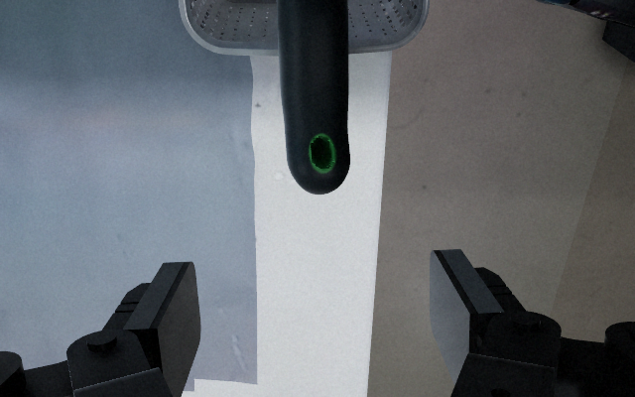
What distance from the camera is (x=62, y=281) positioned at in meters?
0.390

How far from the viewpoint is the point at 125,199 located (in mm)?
361

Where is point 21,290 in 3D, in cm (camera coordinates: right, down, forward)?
(-18.5, 5.7, 39.3)

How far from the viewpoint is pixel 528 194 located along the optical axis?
4.130 ft

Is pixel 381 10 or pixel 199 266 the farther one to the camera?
pixel 199 266

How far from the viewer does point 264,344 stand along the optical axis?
1.388 ft

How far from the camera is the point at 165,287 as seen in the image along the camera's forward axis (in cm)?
13.6

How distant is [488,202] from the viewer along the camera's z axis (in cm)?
126.7

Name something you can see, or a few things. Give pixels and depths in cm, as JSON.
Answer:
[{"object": "garden trowel", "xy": [308, 140], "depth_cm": 23.1}]

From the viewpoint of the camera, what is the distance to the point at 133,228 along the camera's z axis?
0.371 metres

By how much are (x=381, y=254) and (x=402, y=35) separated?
108.6 cm

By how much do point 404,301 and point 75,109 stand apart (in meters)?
1.142

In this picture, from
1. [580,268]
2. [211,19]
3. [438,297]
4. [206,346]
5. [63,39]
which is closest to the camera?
[438,297]

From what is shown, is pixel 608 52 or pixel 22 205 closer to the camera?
pixel 22 205

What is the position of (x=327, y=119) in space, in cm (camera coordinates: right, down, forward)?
(0.4, -2.9, 23.1)

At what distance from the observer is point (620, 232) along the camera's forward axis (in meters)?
1.315

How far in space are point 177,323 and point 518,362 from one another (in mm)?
73

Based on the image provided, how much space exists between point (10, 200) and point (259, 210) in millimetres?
142
